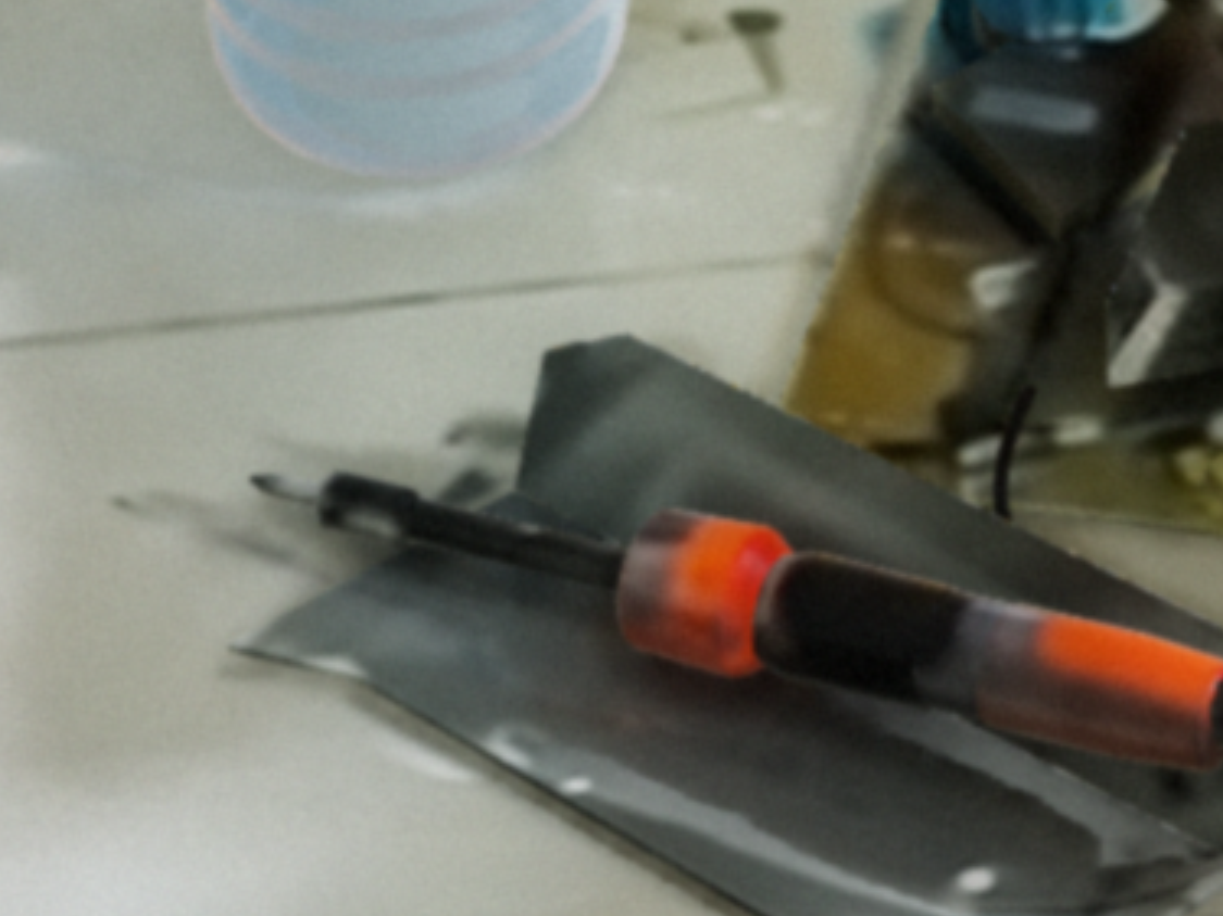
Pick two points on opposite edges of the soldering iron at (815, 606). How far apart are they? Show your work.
Real size ≈ 2.5 cm
Opposite edges: (797, 681), (829, 554)
Apparent size = sqrt((829 - 797)^2 + (681 - 554)^2) = 131 px
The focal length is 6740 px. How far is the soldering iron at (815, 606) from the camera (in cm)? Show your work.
Depth = focal length * real size / apparent size = 6740 * 2.5 / 131 = 128.6 cm
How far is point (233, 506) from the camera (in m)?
1.345
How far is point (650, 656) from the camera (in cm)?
130.7
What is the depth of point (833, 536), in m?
1.305
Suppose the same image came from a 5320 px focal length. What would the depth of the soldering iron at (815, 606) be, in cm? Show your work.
Depth = focal length * real size / apparent size = 5320 * 2.5 / 131 = 101.5 cm
